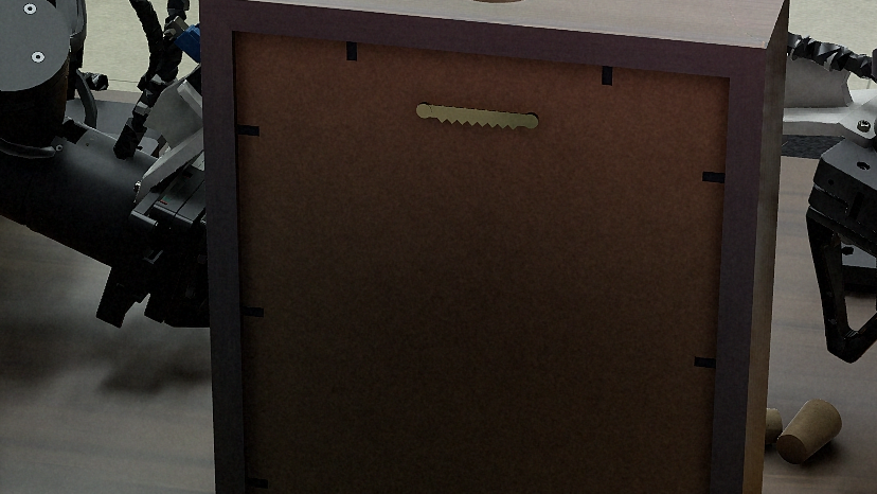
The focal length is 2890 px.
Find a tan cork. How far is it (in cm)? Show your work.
Position in the image: (810, 429)
Opposite edges: (782, 457), (833, 407)
Size in the image = √((833 − 782)² + (457 − 407)²) = 71 px
Real size ≈ 3.5 cm
Distance from the camera = focal length × real size ÷ size in the image = 2890 × 3.5 ÷ 71 = 142.5 cm
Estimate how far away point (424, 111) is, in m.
1.113
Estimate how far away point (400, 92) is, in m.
1.114
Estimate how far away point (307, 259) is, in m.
1.153
